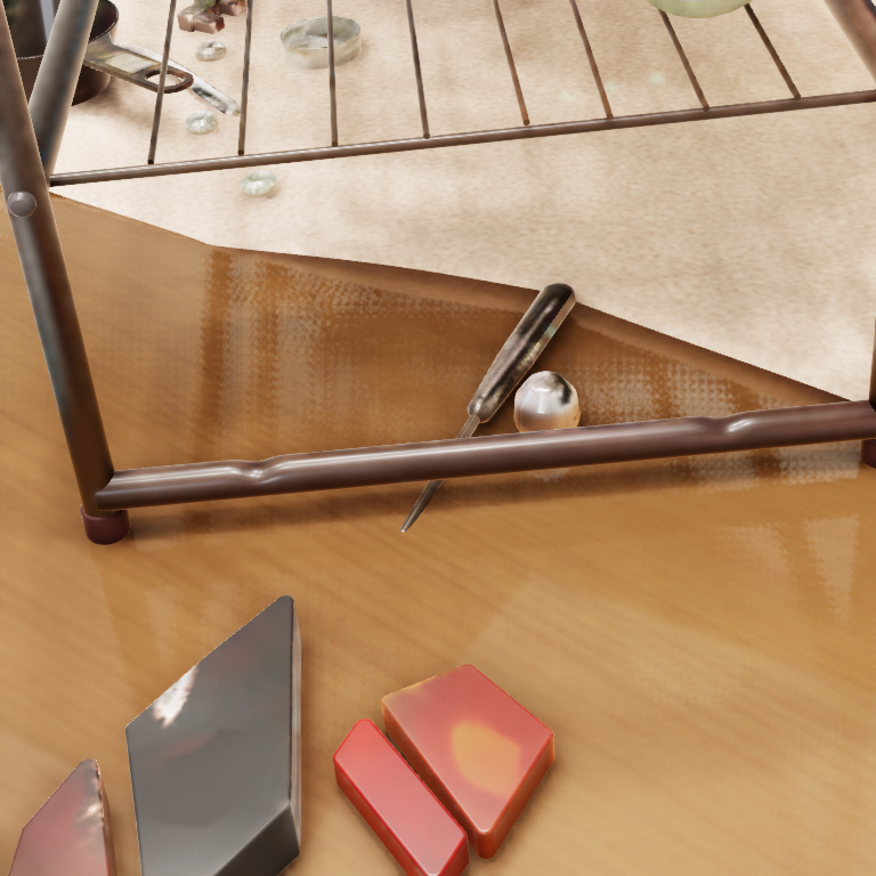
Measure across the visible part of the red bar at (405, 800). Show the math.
Actual size ≈ 2.1 cm
Edge pixels: (372, 829), (425, 784)
Apparent size = √((425 − 372)² + (829 − 784)²) = 70 px
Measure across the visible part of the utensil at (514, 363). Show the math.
Actual size ≈ 1.4 cm
Edge pixels: (498, 352), (527, 371)
Apparent size = √((527 − 498)² + (371 − 352)²) = 35 px
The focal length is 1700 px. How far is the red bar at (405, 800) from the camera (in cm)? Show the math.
Distance = focal length × actual size / apparent size = 1700 × 2.1 / 70 = 51.0 cm
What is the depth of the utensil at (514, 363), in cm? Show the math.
Distance = focal length × actual size / apparent size = 1700 × 1.4 / 35 = 68.0 cm
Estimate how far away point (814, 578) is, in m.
0.578
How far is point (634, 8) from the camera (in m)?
0.968
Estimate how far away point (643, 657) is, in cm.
55.4
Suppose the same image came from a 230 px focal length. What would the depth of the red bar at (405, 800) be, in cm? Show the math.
Distance = focal length × actual size / apparent size = 230 × 2.1 / 70 = 6.9 cm
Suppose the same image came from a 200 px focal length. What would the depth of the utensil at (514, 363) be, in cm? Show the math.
Distance = focal length × actual size / apparent size = 200 × 1.4 / 35 = 8.0 cm
